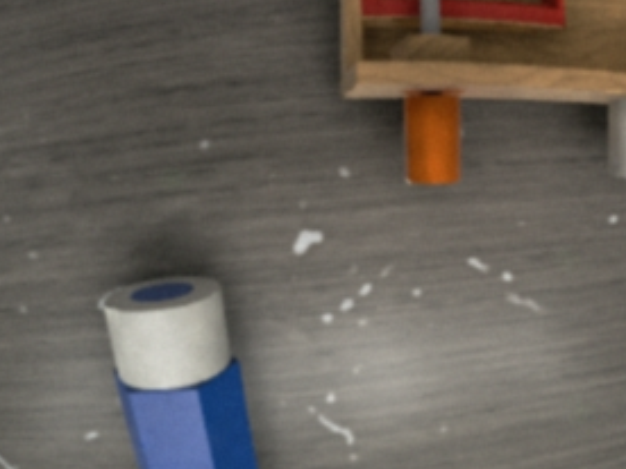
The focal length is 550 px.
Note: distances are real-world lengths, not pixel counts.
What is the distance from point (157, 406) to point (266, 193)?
0.267 feet

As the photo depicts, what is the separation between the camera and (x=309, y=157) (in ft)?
0.626

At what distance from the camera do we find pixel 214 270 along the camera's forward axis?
0.646ft

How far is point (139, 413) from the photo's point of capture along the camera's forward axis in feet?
0.534

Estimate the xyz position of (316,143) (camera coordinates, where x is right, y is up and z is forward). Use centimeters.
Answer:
(0.1, 3.2, 19.0)

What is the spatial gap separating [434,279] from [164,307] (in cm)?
9.9

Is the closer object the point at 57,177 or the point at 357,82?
the point at 357,82

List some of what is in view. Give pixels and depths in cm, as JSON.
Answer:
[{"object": "blue white cylinder", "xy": [148, 316], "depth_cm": 15.7}]

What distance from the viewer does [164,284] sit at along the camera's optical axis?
18.7 cm

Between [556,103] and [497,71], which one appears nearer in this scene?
[497,71]

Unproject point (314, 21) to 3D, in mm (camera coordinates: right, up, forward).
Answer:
(-1, 75, 182)

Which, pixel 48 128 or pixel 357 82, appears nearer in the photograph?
pixel 357 82

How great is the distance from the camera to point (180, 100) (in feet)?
0.610

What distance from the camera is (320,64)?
185mm

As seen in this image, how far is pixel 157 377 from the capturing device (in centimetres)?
16.1

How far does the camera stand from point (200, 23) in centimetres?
18.1

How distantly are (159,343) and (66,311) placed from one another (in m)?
0.063

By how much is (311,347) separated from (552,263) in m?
0.100
